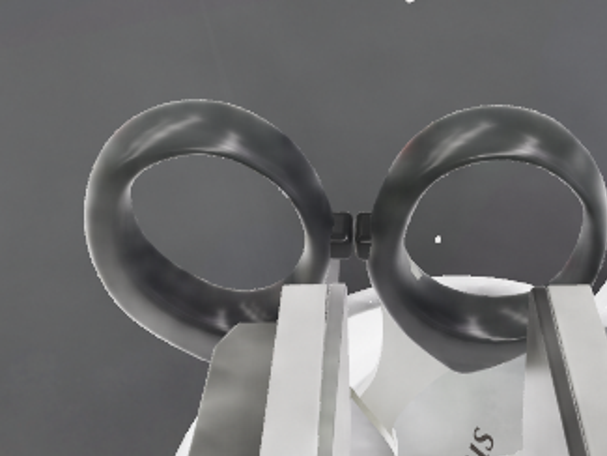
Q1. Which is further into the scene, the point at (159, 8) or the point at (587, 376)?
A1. Probably the point at (159, 8).

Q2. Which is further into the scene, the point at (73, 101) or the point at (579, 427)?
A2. Probably the point at (73, 101).

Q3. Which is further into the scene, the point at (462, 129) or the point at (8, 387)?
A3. Probably the point at (8, 387).

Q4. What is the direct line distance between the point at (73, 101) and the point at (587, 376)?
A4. Around 205 mm.

